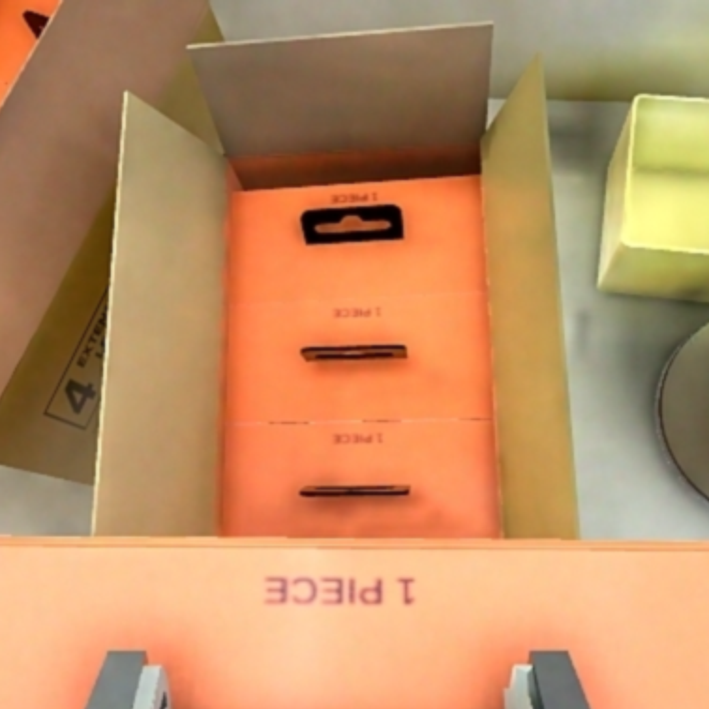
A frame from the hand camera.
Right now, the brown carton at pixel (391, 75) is 254mm from the gripper tips.
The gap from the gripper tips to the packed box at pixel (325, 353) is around 223mm.
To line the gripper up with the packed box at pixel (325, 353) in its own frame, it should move 6mm to the left and 72mm down.
